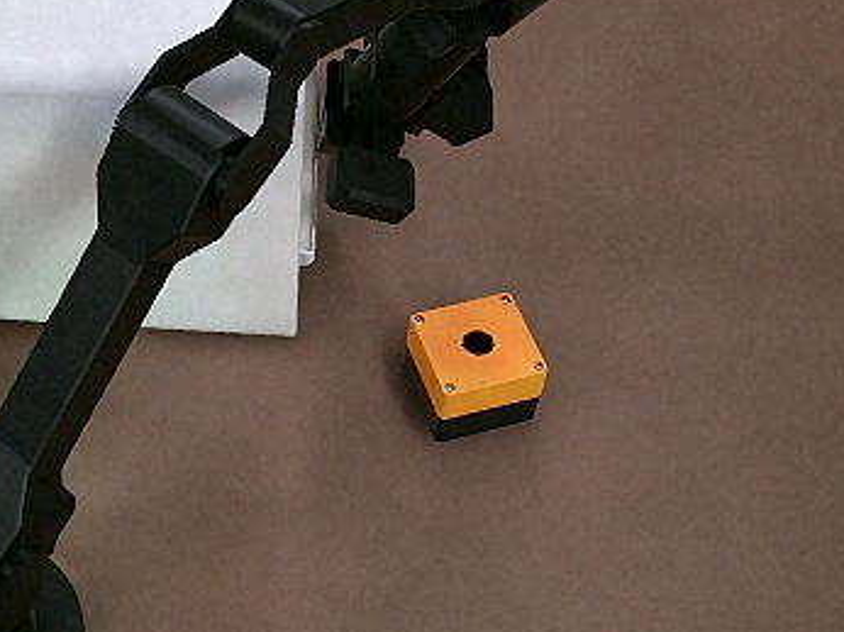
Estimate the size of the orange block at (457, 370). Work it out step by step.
True size ≈ 9.9 cm
Endpoints: (410, 382), (539, 350)
Size in the image = √((539 - 410)² + (382 - 350)²) = 133 px
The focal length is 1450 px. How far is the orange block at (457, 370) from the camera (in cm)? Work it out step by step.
Depth = focal length × true size / size in the image = 1450 × 9.9 / 133 = 107.9 cm
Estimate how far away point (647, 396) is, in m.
1.070
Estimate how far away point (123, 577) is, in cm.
98.7
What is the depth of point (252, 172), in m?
0.791
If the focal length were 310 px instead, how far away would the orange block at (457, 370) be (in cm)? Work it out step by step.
Depth = focal length × true size / size in the image = 310 × 9.9 / 133 = 23.1 cm
